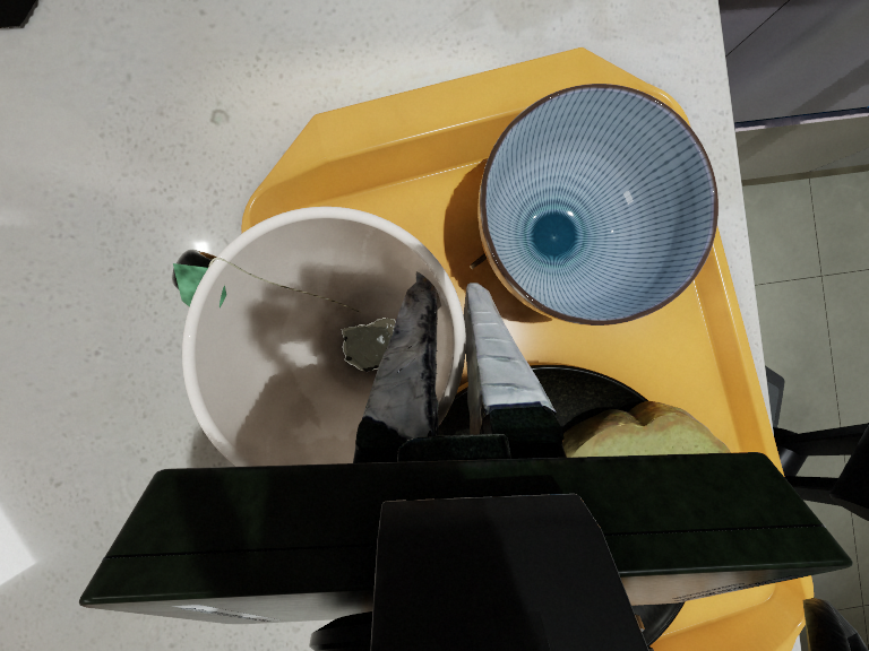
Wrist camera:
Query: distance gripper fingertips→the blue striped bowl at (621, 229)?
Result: 14.0 cm
